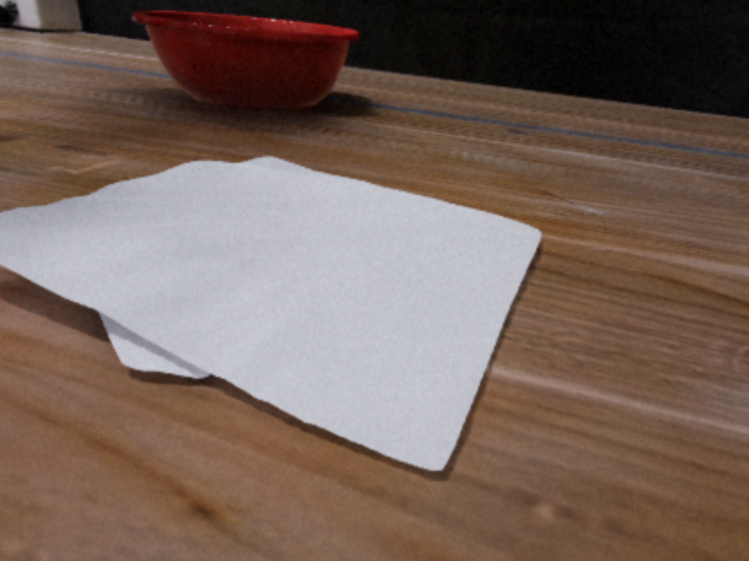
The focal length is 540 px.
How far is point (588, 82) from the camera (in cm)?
66.4
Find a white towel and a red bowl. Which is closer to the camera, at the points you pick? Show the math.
White towel: pixel (316, 285), depth ≈ 15.5 cm
Red bowl: pixel (247, 55), depth ≈ 36.6 cm
Compare the depths: 15.5 < 36.6
Closer: white towel
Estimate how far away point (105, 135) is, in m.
0.305
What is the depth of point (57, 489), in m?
0.095
